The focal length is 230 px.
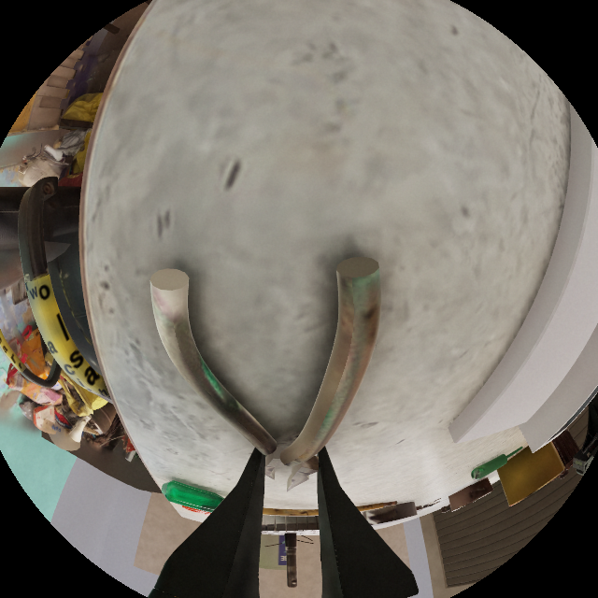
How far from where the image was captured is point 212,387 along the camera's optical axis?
0.06 meters

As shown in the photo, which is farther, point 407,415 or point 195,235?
point 407,415

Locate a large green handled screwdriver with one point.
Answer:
(178, 497)

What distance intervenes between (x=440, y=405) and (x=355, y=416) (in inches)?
1.68

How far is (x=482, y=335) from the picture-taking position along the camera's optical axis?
6.6 cm

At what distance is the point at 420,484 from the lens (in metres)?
0.17

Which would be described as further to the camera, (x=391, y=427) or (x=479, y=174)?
(x=391, y=427)

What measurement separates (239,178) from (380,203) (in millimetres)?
31

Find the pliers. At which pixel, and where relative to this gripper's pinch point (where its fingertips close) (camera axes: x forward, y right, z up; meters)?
[355,356], offset (-0.044, 0.017, 0.067)

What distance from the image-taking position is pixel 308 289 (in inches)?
2.24

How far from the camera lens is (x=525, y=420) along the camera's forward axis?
0.306ft

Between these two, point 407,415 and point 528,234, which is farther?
point 407,415

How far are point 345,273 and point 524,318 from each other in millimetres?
87

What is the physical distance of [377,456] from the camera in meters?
0.11

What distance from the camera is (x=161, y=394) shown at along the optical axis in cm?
8.1

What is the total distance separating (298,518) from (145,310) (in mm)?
331

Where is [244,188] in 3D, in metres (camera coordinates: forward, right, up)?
(0.045, -0.012, 0.024)

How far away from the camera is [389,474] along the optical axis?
0.434 feet

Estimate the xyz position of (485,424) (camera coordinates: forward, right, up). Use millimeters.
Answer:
(81, 99, -67)
